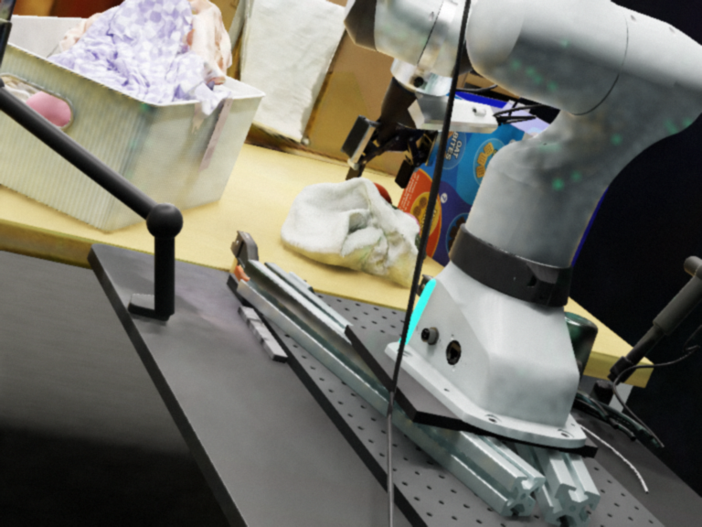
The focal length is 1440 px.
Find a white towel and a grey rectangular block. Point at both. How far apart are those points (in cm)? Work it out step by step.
White towel: at (357, 214), depth ≈ 189.1 cm
Grey rectangular block: at (260, 336), depth ≈ 149.6 cm
Gap across the image ≈ 17.3 cm
Depth gap = 189.1 - 149.6 = 39.5 cm
Total distance = sqrt(gap across the image^2 + depth gap^2) = sqrt(17.3^2 + 39.5^2) = 43.1 cm
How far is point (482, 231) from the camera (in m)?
1.377
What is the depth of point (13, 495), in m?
2.569
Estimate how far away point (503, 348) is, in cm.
132.2
